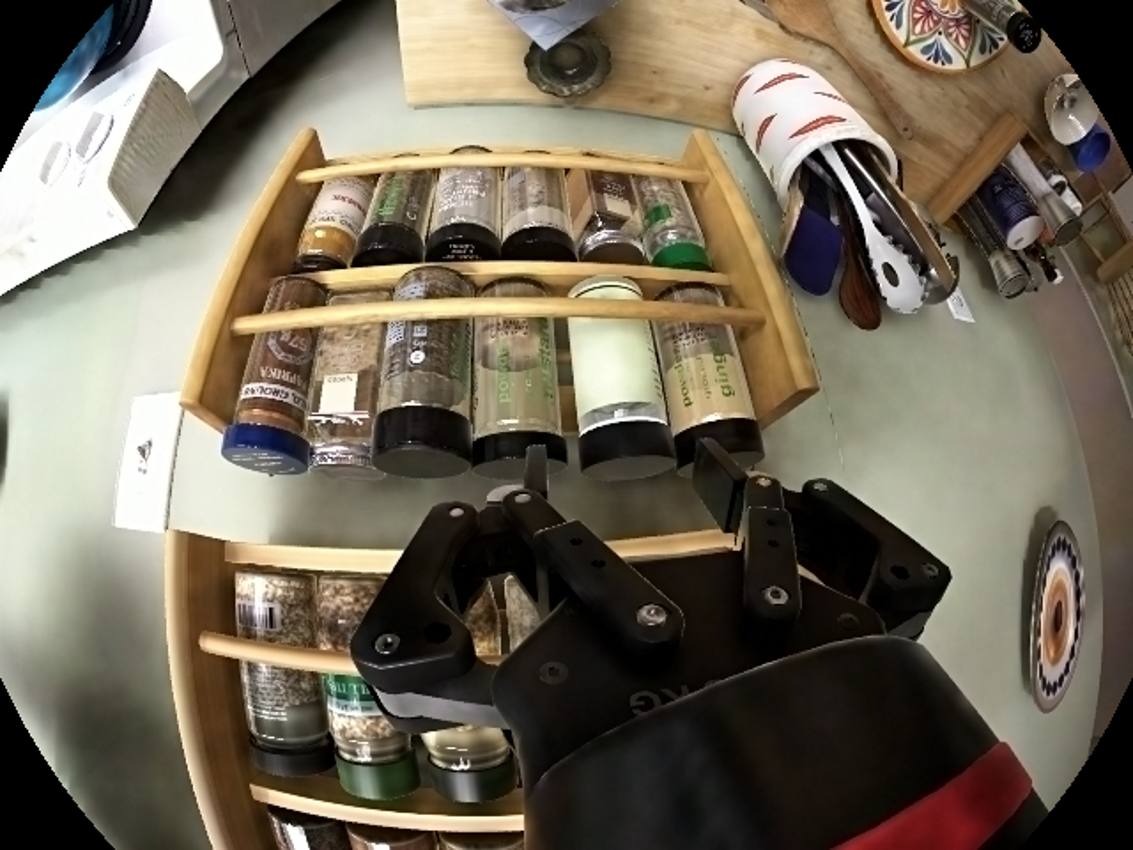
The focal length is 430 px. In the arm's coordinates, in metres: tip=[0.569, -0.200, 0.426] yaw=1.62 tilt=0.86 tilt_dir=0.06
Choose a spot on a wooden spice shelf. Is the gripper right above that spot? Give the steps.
Wooden spice shelf: pixel (755, 275)
Where the gripper would land: (559, 42)
Gap right in the image ≈ 0.096 m
Gap up in the image ≈ -0.009 m
Image right, in the arm's axes = (cos(yaw), sin(yaw)) = (cos(1.62), sin(1.62)) = (-0.049, 0.999)
Image up, in the arm's axes = (-sin(yaw), cos(yaw)) = (-0.999, -0.049)
Move = gap right × image right + gap up × image up = 0.096 × (-0.049, 0.999) + (-0.009) × (-0.999, -0.049) = (0.004, 0.096) m
Target = tip + move = (0.569, -0.200) + (0.004, 0.096) = (0.573, -0.104) m
Distance to move = √(0.004² + 0.096²) = 0.096 m
Lined up (within 0.02 m)? 0.096 ≥ 0.02, so no
